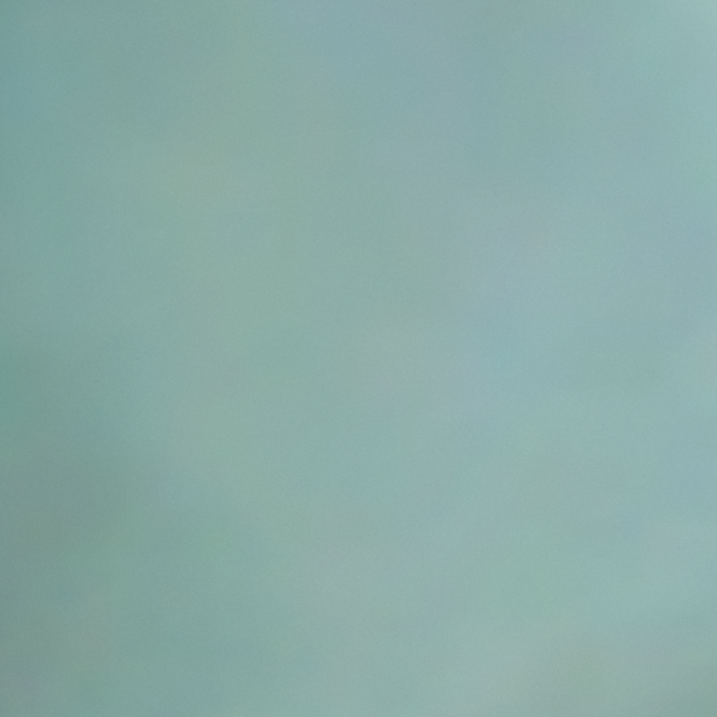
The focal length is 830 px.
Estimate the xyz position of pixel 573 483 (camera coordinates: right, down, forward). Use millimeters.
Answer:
(10, 6, 40)

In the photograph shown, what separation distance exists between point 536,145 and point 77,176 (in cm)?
1.9

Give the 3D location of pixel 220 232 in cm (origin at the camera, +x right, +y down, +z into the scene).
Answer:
(-0.6, -0.5, 3.6)

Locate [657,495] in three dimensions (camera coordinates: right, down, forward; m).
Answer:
(0.015, 0.007, 0.040)

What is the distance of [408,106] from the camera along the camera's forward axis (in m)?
0.03

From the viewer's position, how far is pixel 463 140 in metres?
0.04

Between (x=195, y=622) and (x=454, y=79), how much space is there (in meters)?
0.03

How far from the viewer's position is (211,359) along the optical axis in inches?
1.51

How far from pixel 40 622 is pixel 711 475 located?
35 millimetres

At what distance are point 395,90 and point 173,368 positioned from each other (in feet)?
0.05

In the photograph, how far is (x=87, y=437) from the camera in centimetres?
4.0

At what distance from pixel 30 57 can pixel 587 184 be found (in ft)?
0.08

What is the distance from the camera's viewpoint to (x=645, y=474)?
40 millimetres

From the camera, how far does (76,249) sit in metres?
0.04

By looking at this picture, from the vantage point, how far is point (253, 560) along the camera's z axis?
42mm

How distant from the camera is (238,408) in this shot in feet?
0.13

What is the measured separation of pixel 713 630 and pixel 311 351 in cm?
2.6

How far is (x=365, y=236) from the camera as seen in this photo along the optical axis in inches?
1.42
